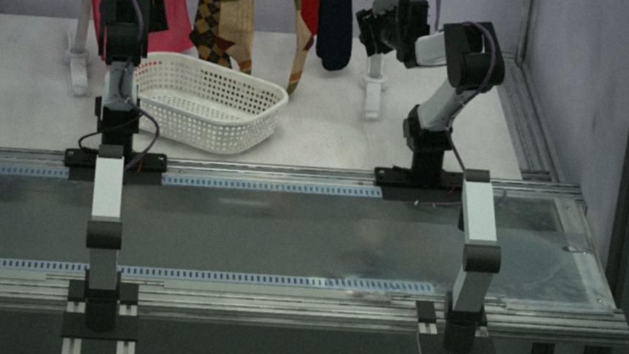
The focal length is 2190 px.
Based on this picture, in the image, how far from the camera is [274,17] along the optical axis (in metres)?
5.046

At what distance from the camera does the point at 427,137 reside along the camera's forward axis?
429.4 centimetres

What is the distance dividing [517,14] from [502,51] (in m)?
0.092

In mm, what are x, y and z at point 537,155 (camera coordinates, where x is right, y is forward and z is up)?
(467, 4597, 45)

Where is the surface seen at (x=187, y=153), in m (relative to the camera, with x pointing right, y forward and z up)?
(-0.254, 4.383, 0.048)

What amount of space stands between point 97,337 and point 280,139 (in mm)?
928

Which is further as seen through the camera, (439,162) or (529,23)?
(529,23)

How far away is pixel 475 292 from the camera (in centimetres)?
362.7

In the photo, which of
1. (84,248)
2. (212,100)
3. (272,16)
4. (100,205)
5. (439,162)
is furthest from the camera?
(272,16)

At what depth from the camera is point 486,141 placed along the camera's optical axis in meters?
4.569

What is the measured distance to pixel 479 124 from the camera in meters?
4.644

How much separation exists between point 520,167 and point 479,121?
15.1cm

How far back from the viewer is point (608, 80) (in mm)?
4228

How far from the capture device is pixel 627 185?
407.6 centimetres

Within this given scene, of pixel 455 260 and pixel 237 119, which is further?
pixel 237 119

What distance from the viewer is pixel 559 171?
4.558 m

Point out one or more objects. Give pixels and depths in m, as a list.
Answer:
- white perforated basket (205, 132): 4.359 m
- clothes rack (79, 77): 4.630 m
- beige ribbed sock (232, 20): 4.557 m

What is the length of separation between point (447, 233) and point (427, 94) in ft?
2.221
